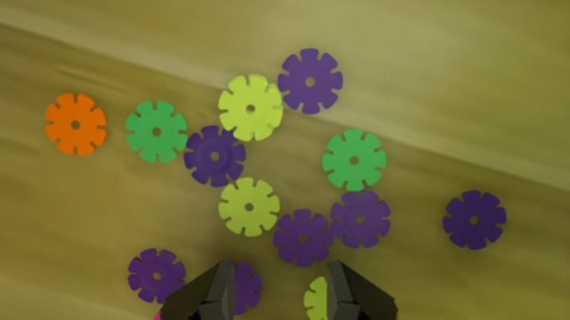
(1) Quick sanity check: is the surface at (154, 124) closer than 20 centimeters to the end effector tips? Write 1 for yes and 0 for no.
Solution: 1
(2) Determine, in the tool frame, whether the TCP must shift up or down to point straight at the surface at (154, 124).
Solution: up
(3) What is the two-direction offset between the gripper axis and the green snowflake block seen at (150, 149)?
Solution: 6.8 centimeters to the left; 6.2 centimeters up
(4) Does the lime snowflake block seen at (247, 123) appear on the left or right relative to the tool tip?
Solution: left
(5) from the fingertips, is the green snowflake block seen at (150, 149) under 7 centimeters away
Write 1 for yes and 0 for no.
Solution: 0
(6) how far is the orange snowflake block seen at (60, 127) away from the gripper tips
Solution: 14.0 centimeters
